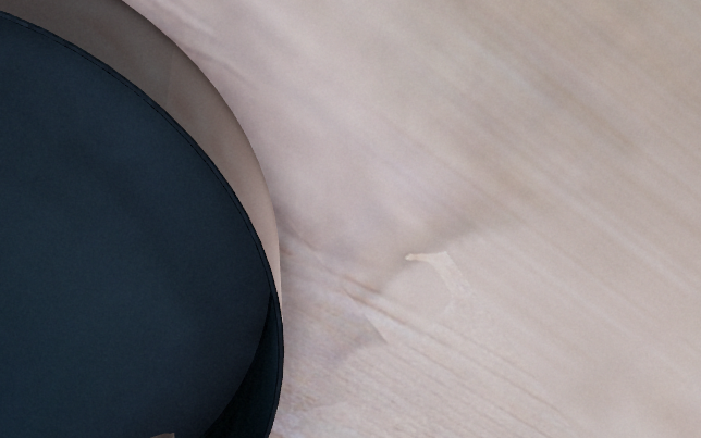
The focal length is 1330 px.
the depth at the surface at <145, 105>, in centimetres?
about 25.9 centimetres
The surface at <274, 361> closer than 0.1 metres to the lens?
no
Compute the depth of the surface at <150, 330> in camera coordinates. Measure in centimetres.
about 28.8 centimetres
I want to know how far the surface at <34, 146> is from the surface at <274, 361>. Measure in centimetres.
about 6.5 centimetres
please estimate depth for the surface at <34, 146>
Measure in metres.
about 0.263 metres
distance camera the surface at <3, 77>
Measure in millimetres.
about 255 millimetres
